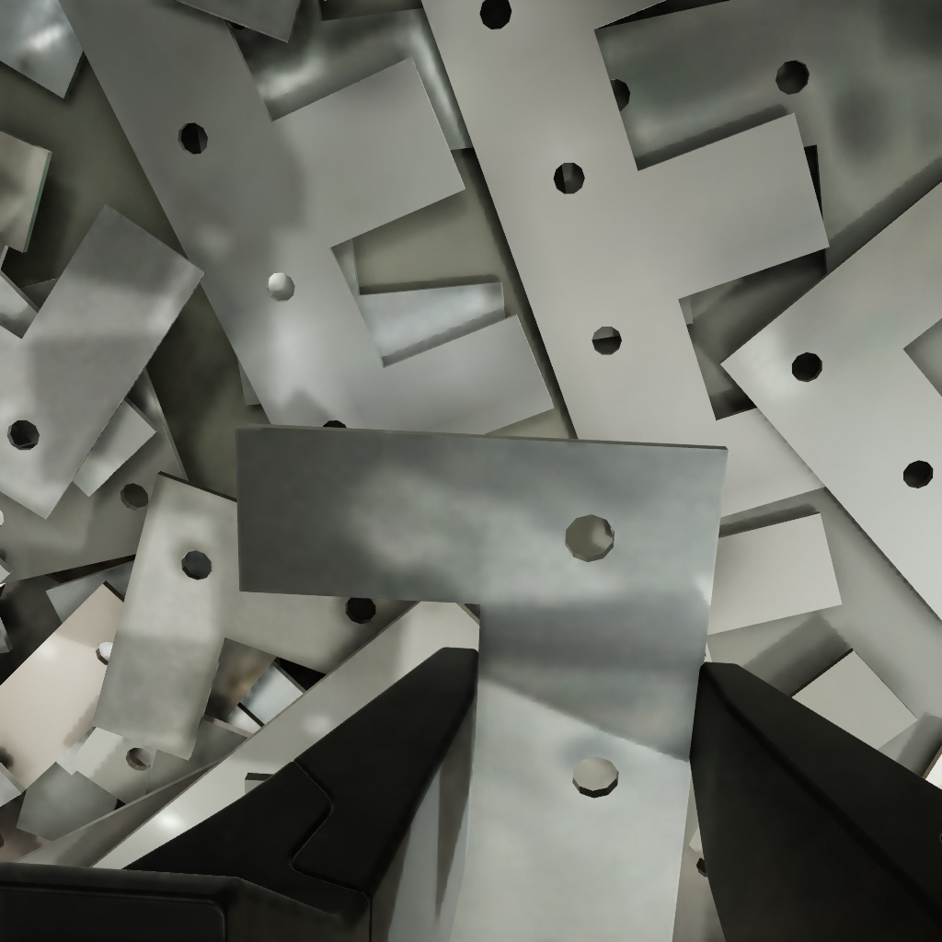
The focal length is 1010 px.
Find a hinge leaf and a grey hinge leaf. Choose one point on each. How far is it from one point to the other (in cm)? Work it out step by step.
Hinge leaf: pixel (373, 128), depth ≈ 16.2 cm
Grey hinge leaf: pixel (81, 343), depth ≈ 15.9 cm
Offset in the image plane ≈ 5.8 cm
Depth offset = 16.2 − 15.9 = 0.3 cm
Straight-line distance = √(offset in the image plane² + depth offset²) = √(5.8² + 0.3²) = 5.8 cm
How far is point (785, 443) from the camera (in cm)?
17.4
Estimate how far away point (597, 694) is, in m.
0.106
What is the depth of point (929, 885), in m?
0.061
